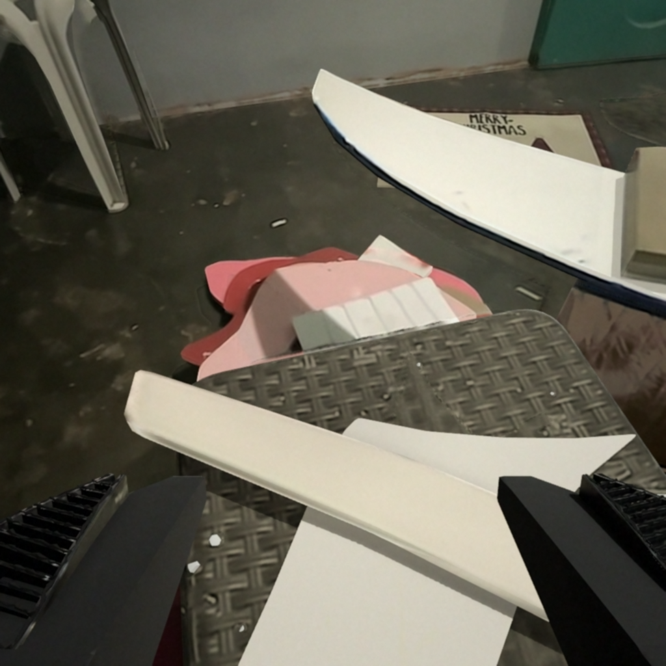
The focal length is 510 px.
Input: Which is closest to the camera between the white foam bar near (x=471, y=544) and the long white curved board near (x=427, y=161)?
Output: The white foam bar.
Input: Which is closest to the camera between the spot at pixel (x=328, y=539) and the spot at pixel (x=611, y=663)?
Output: The spot at pixel (x=611, y=663).
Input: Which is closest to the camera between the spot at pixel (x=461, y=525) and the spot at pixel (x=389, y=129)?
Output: The spot at pixel (x=461, y=525).
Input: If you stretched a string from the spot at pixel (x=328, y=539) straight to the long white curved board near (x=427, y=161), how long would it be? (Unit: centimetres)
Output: About 41.5 centimetres.
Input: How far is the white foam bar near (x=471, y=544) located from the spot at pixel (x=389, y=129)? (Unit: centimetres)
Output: About 48.0 centimetres.
